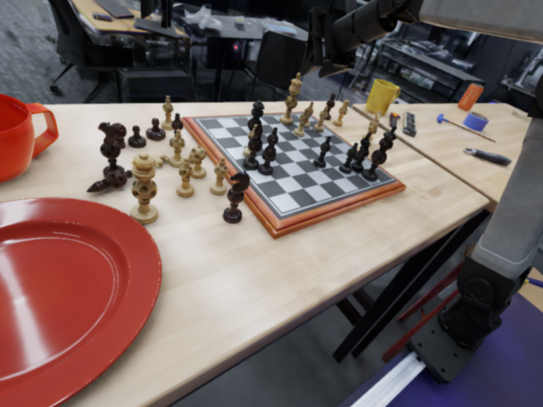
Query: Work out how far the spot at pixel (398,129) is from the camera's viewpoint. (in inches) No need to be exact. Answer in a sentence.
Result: Relative to the camera, the spot at pixel (398,129) sits at a depth of 38 inches.
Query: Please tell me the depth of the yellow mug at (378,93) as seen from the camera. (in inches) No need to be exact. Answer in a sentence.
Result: The yellow mug at (378,93) is at a depth of 38 inches.
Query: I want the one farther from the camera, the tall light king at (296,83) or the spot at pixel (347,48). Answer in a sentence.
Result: Of the tall light king at (296,83) and the spot at pixel (347,48), the one farther from the camera is the tall light king at (296,83).
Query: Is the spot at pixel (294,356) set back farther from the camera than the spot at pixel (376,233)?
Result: yes
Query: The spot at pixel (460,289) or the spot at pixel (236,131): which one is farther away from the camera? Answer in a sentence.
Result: In terms of distance to the camera, between the spot at pixel (460,289) and the spot at pixel (236,131) the larger belongs to the spot at pixel (236,131).
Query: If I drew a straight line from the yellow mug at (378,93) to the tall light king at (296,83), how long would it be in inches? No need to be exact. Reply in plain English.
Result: Straight-line distance, the yellow mug at (378,93) to the tall light king at (296,83): 18 inches.
